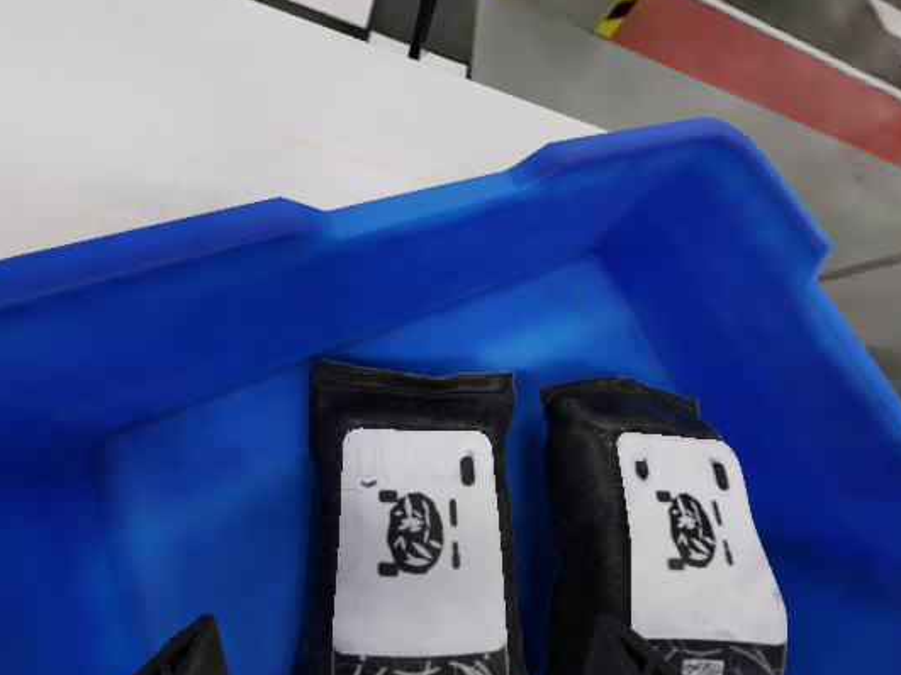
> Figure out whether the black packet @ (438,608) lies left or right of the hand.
Right
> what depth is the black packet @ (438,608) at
102 mm
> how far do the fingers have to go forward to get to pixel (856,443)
56 mm
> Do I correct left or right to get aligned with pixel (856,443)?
Right
